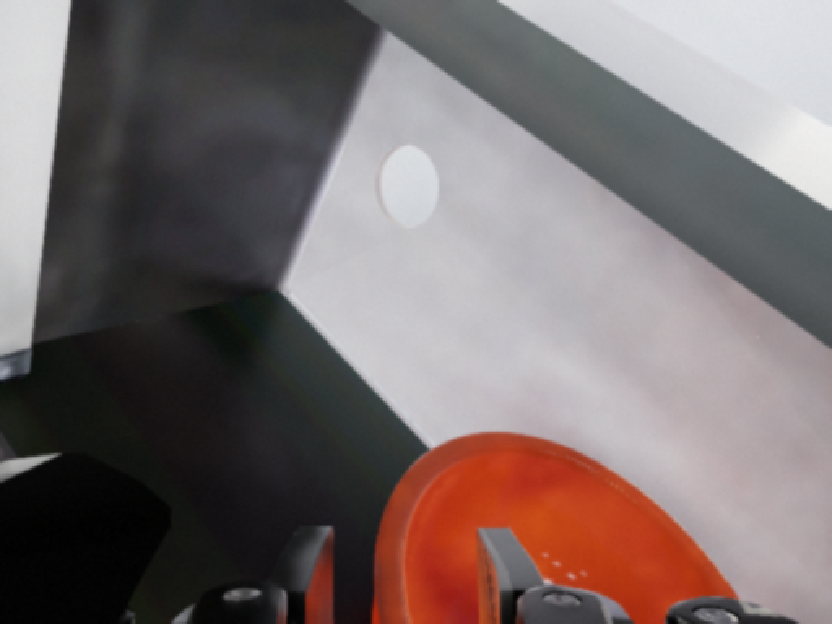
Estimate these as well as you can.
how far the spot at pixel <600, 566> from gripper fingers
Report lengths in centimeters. 9.3 centimeters
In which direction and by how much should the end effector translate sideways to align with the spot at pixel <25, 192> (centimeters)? left 9.5 centimeters
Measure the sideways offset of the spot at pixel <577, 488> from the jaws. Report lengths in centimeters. right 5.1 centimeters
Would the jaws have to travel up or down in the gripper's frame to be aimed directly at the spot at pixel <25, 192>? up
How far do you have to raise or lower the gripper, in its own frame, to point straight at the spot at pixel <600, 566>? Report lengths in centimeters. down 2.1 centimeters
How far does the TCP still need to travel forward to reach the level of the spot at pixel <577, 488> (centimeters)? 6.6 centimeters
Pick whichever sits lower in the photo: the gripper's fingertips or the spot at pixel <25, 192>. the gripper's fingertips
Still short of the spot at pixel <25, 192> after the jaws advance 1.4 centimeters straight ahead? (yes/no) yes
